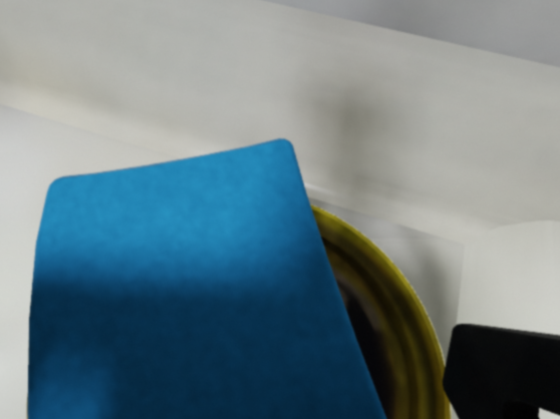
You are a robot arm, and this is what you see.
(1) To line the tool tip up with the point at [421, 166], do you move up or down in the image?
A) up
B) down
Solution: A
(2) Quick one: fingertip distance to the point at [222, 291]?
A) 3.7 cm
B) 1.8 cm
Solution: B
(3) Estimate how far the point at [421, 166] sits to the left or right of the gripper tips.
A) left: 10.7 cm
B) right: 10.7 cm
Solution: B
